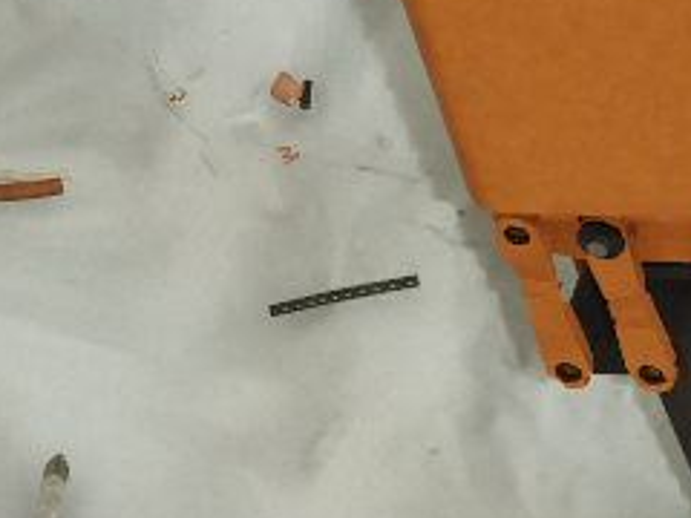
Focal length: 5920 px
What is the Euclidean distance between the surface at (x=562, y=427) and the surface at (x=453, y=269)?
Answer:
Around 0.05 m.
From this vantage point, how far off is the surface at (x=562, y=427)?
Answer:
Around 1.38 m.
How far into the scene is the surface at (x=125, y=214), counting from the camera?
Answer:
Around 1.41 m.
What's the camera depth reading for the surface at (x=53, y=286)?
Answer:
Around 1.39 m.
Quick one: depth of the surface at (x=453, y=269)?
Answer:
Around 1.41 m.
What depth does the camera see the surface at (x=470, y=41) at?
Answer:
Around 1.20 m.
